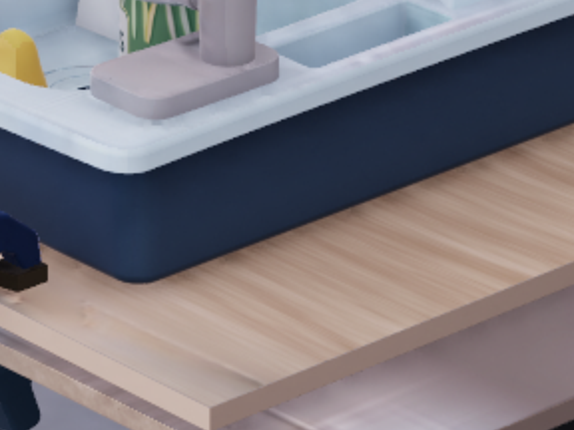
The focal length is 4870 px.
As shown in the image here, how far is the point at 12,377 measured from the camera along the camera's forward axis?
7.500ft

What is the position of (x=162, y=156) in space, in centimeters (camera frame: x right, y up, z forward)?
(-5.7, 2.7, 223.4)

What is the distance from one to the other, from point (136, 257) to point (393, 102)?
16.4cm

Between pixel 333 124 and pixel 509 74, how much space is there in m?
0.12

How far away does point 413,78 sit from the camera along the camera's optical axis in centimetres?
235.5

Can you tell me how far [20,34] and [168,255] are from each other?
0.17m

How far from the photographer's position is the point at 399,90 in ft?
7.71

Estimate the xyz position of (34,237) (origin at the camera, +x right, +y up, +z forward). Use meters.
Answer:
(-0.118, -0.011, 2.274)

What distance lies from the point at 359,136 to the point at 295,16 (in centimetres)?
13.3

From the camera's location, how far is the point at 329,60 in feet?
7.76

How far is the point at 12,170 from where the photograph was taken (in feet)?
7.59

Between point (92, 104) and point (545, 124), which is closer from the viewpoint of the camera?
point (92, 104)

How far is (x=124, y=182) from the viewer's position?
2.25m

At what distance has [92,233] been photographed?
2.28 meters

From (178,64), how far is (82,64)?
0.594 ft

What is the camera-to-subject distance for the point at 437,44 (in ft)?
7.70

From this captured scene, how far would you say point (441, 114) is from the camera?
237.9 centimetres

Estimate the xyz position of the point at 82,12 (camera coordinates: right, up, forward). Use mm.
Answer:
(-105, 104, 2496)

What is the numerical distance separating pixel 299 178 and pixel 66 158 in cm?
11.9

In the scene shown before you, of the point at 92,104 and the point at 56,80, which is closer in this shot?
the point at 92,104
